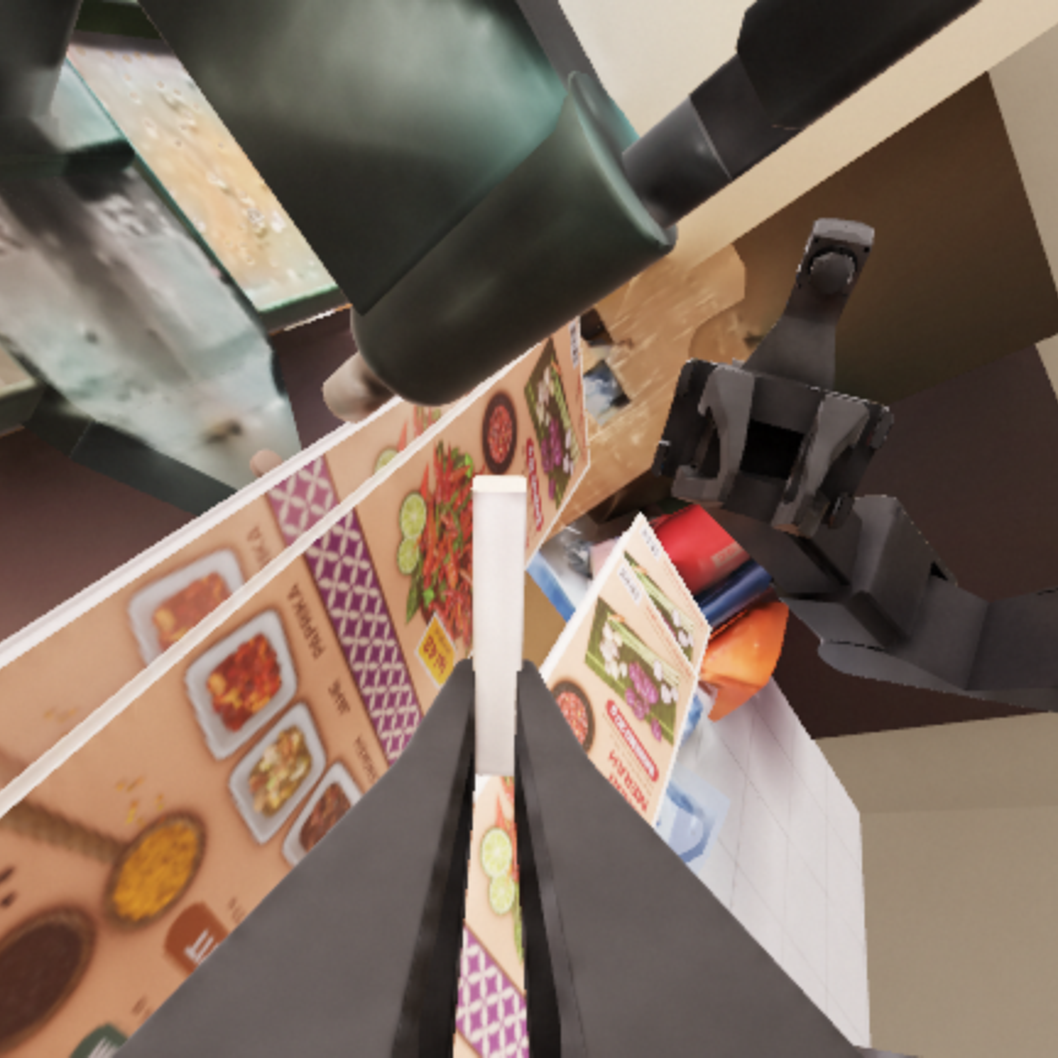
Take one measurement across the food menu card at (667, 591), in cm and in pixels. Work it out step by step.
Actual span ≈ 13.2 cm
Edge pixels: (629, 529), (705, 653)
Span in the image = √((705 - 629)² + (653 - 529)²) = 145 px
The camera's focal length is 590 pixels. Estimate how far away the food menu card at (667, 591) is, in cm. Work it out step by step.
Depth = focal length × actual span / span in the image = 590 × 13.2 / 145 = 53.7 cm
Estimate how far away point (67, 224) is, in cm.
20.8
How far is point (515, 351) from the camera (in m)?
0.15
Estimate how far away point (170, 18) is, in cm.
13.2
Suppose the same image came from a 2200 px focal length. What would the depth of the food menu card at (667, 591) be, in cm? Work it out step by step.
Depth = focal length × actual span / span in the image = 2200 × 13.2 / 145 = 200.3 cm
